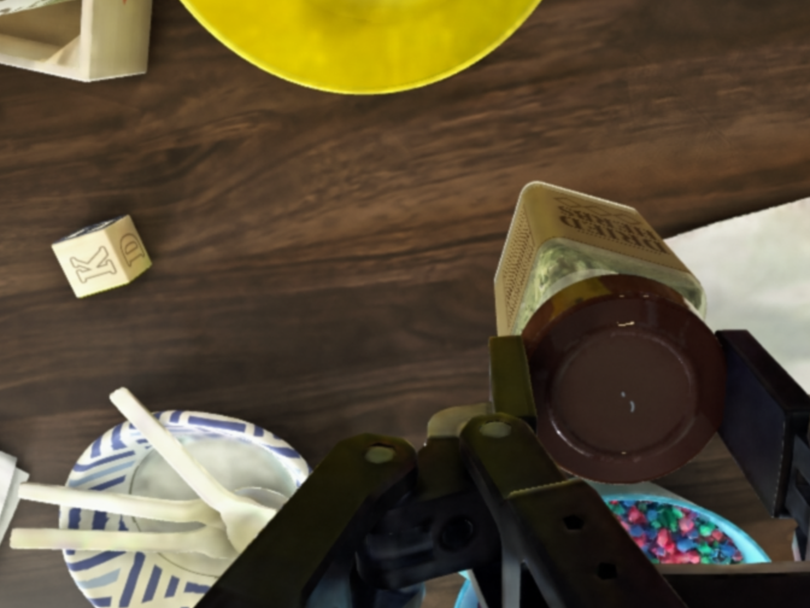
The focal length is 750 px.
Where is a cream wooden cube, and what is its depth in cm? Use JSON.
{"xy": [123, 258], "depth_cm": 37.3}
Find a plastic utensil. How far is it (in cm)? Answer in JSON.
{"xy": [69, 539], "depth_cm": 40.5}
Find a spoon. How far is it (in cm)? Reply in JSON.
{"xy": [170, 509], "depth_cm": 41.1}
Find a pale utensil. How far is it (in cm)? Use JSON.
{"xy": [244, 510], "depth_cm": 42.4}
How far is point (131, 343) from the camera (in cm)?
41.4
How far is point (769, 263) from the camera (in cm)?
38.8
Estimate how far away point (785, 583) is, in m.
0.09
